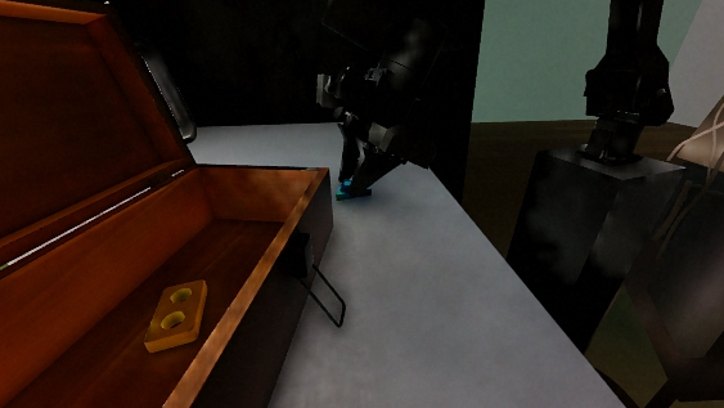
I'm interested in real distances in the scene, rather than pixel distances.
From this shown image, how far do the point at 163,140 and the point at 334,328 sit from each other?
0.231 meters

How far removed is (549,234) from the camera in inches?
20.22

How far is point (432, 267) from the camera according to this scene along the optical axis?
0.234m

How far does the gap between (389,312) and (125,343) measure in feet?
0.542

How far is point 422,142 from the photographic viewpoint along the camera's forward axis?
0.825 ft

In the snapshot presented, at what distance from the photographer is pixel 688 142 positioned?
503 mm

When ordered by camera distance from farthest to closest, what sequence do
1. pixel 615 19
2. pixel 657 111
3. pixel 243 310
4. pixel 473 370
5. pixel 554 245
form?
pixel 554 245, pixel 657 111, pixel 615 19, pixel 473 370, pixel 243 310

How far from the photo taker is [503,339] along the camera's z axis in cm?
17.7

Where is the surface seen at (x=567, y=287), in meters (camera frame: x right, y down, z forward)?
(0.366, 0.147, 0.500)

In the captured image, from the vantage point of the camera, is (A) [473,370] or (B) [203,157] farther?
(B) [203,157]

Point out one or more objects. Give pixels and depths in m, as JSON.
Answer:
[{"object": "yellow block", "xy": [194, 294], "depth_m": 0.186}]

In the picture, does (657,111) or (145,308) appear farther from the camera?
(657,111)

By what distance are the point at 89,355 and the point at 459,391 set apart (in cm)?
21.1

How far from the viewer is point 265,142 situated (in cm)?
57.1

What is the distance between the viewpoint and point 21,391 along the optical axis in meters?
0.142

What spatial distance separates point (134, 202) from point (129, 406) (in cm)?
12.9

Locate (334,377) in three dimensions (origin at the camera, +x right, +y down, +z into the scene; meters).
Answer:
(-0.016, 0.097, 0.157)

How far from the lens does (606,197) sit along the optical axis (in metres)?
0.413
